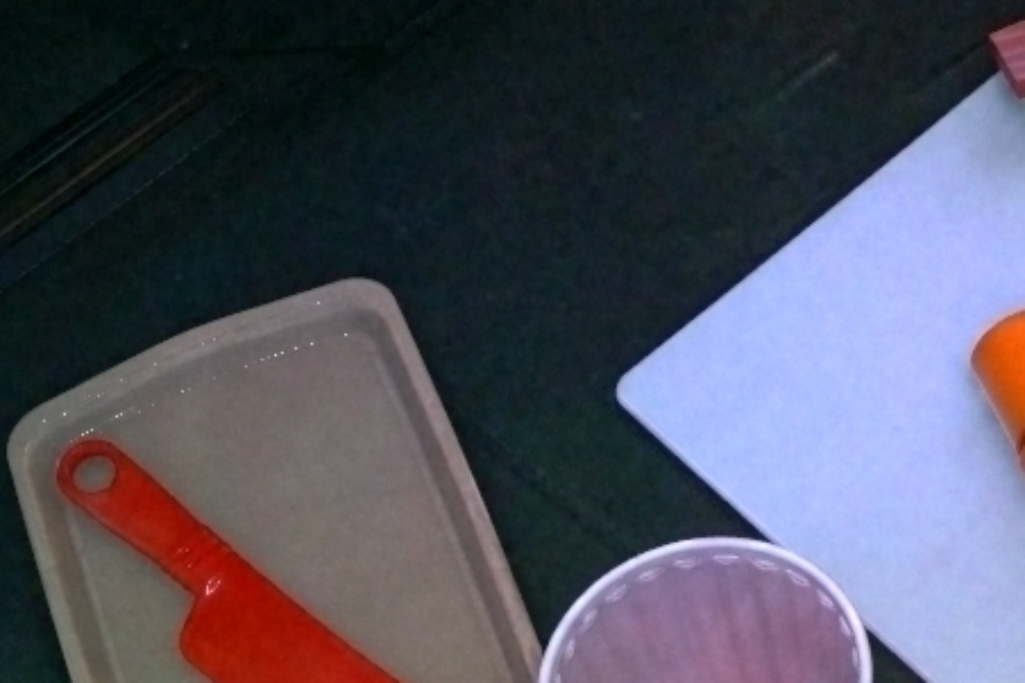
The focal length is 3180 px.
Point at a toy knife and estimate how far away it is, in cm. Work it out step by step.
Pixel: (305, 659)
Endpoints: (206, 677), (277, 587)
Apparent size = sqrt((277 - 206)**2 + (677 - 587)**2) = 115 px
Physical size ~ 3.9 cm
Depth = focal length * physical size / apparent size = 3180 * 3.9 / 115 = 107.8 cm
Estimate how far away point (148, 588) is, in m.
1.11
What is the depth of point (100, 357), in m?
1.17
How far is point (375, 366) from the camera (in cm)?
114.9
